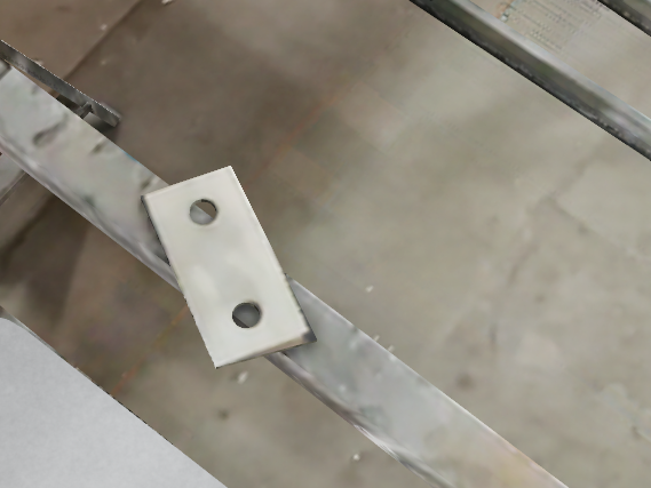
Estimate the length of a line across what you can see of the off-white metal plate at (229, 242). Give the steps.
Actual size ≈ 5.0 cm
Edge pixels: (180, 289), (272, 249)
Apparent size = sqrt((272 - 180)^2 + (289 - 249)^2) = 100 px
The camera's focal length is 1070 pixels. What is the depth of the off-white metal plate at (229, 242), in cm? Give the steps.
Depth = focal length * actual size / apparent size = 1070 * 5.0 / 100 = 53.5 cm
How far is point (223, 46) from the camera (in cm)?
152.9
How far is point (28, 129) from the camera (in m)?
0.55
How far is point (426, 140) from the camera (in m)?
1.50
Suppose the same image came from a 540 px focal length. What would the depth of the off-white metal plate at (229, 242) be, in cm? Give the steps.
Depth = focal length * actual size / apparent size = 540 * 5.0 / 100 = 27.0 cm
